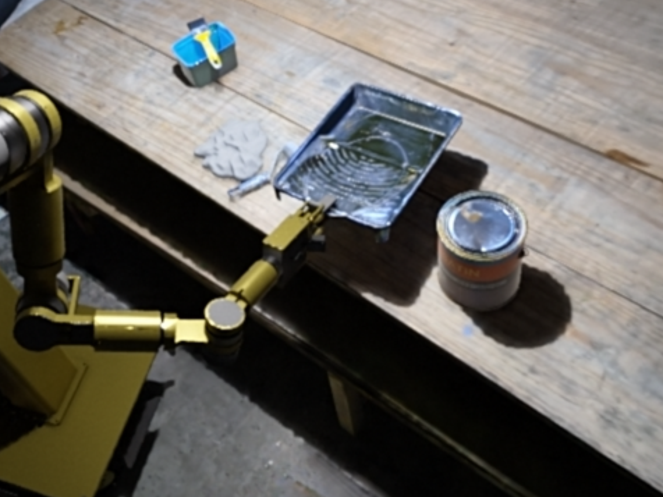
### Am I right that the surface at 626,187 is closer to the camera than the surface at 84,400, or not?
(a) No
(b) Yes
b

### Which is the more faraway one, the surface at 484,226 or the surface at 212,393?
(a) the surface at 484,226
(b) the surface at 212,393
b

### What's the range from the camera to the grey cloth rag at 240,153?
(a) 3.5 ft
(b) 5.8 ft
b

